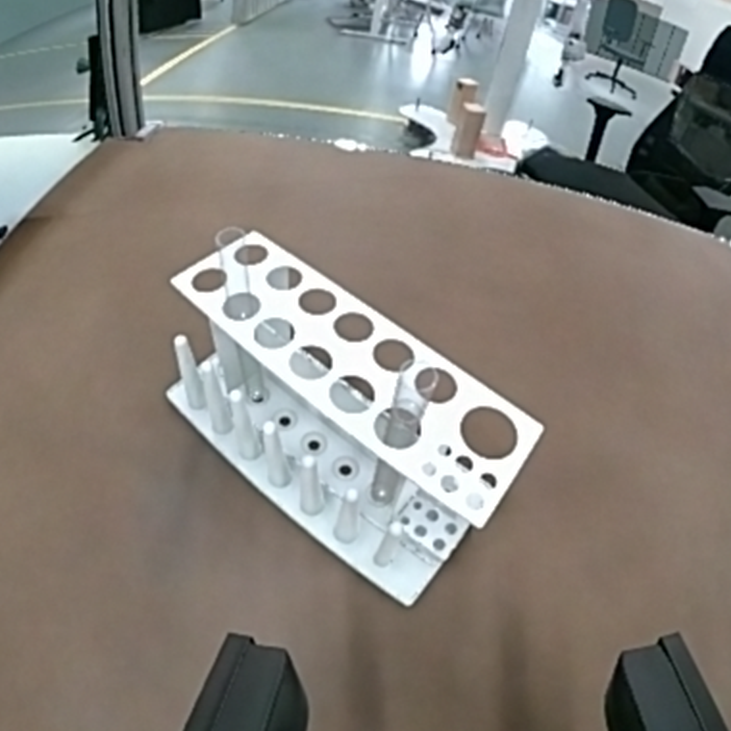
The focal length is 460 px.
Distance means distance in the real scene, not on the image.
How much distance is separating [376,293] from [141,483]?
0.255m

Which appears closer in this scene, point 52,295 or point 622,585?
point 622,585

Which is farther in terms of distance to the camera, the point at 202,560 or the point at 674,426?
the point at 674,426

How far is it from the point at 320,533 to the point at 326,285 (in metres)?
0.153

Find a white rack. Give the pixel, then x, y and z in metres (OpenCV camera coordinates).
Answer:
[424, 522], at (0.034, 0.098, 0.270)

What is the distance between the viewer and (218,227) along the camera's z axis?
44.6 cm

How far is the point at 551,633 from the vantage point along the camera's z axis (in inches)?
9.48

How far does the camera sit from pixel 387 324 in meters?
0.257

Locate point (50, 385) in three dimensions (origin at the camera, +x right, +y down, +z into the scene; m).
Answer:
(-0.260, 0.022, 0.316)

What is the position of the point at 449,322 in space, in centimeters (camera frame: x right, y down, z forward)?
(7.4, -3.8, 39.6)

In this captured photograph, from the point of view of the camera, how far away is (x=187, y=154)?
0.535 m

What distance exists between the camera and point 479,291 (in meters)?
0.425

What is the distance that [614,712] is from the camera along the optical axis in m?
0.062

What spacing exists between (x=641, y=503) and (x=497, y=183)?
0.446m

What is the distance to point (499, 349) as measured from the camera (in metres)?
0.382

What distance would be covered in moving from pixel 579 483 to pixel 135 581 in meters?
0.316

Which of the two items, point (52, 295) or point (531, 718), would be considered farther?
point (52, 295)

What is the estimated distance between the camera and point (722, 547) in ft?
0.890

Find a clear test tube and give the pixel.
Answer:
(418, 374)
